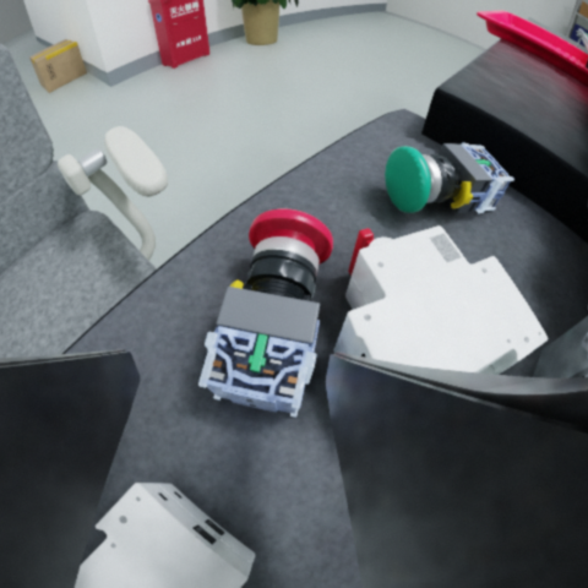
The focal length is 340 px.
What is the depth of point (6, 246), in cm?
51.1
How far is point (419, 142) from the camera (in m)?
0.23
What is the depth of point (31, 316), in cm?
47.5
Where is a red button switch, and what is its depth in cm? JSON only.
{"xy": [266, 319], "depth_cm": 12.3}
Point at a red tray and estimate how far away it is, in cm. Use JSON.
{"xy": [555, 54], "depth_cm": 29.2}
